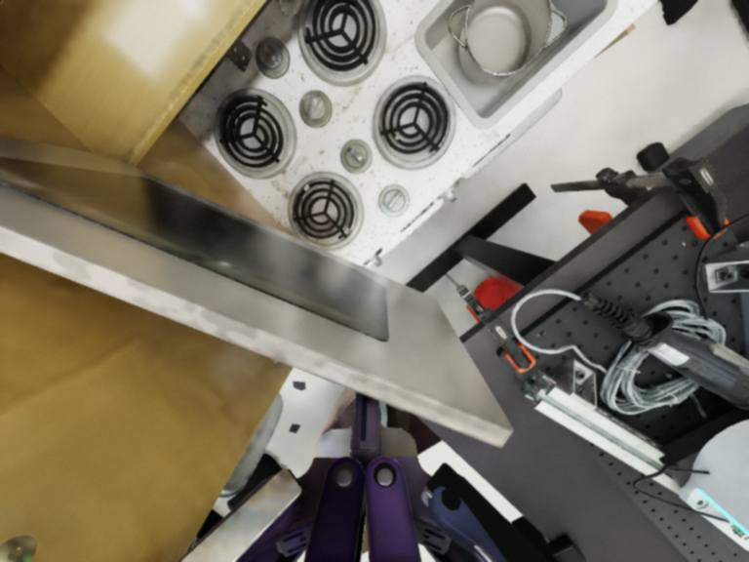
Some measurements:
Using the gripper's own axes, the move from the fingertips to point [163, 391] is 114 millimetres left, 24 millimetres down and 15 millimetres forward.
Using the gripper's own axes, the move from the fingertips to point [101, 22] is 207 millimetres left, 177 millimetres up and 190 millimetres forward.
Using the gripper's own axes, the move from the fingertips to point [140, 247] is 93 millimetres left, 61 millimetres up and 16 millimetres forward.
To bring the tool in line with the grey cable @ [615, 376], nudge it right.
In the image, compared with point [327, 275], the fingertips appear lower.
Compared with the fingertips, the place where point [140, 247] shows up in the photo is higher.
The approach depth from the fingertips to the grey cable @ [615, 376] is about 165 millimetres.
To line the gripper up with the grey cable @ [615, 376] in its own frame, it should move 322 millimetres right and 178 millimetres down.
